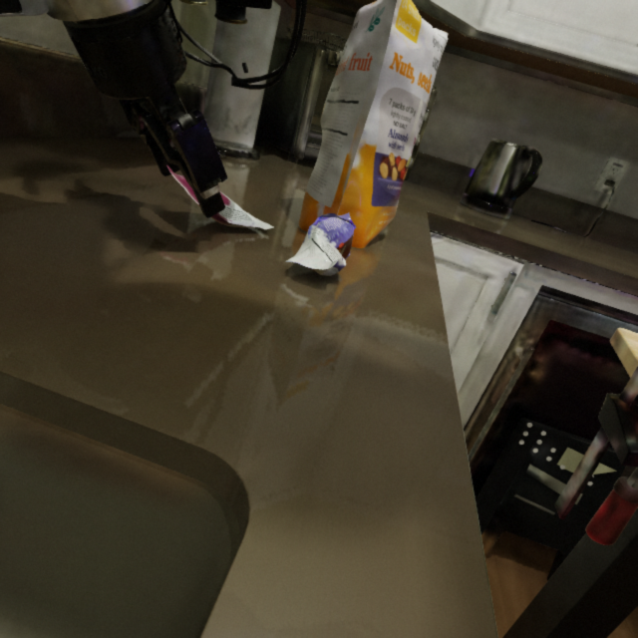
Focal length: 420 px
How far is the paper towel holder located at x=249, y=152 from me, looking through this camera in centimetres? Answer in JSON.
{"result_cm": 97.6}

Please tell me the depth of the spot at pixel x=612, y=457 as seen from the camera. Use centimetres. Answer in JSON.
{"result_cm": 116.4}

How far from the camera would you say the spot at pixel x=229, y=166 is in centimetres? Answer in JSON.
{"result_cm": 82.6}

